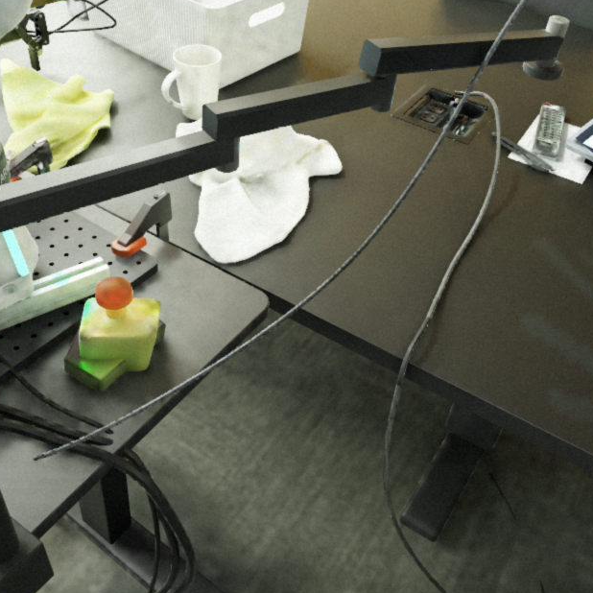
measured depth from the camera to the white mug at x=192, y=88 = 1.20 meters
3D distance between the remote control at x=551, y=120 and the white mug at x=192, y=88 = 0.66 meters
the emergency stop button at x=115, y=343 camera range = 0.73 meters
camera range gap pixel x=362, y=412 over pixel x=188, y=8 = 0.49 meters
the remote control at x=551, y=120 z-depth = 1.31 meters
